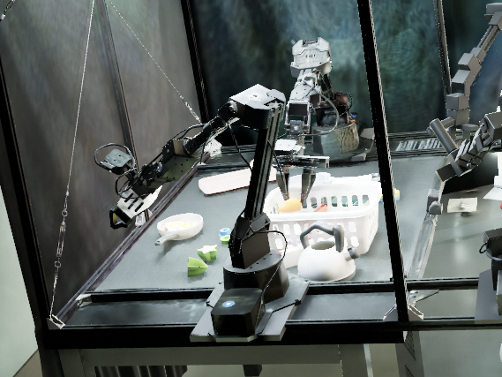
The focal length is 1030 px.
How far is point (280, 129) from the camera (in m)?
3.223
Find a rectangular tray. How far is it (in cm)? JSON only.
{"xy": [225, 180], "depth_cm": 297.6}
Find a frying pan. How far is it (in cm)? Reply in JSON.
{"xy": [185, 217], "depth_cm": 267.1}
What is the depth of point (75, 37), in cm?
242.6
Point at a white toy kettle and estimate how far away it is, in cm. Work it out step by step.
Pixel: (315, 261)
Edge pixels: (302, 251), (359, 251)
Size in pixels = 359 - 302 = 57 px
Actual size ≈ 12.5 cm
Depth = focal length · actual size / size in pixels = 1030 · 12.5 / 57 = 225.9 cm
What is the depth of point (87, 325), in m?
2.155
